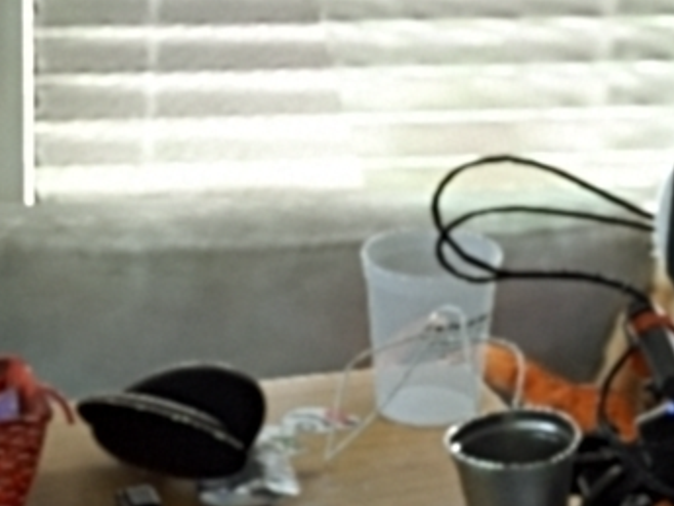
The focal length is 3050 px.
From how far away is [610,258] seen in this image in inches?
134.54

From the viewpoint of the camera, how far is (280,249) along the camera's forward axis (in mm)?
3369

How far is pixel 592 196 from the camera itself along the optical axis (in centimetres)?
352.2

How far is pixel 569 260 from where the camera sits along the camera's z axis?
340.9cm

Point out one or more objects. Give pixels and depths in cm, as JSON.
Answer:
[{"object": "foil packet", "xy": [270, 483], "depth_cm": 236.5}, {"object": "silver cup", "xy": [530, 469], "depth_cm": 215.6}]

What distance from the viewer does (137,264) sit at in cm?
333.5

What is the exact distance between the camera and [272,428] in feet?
8.283
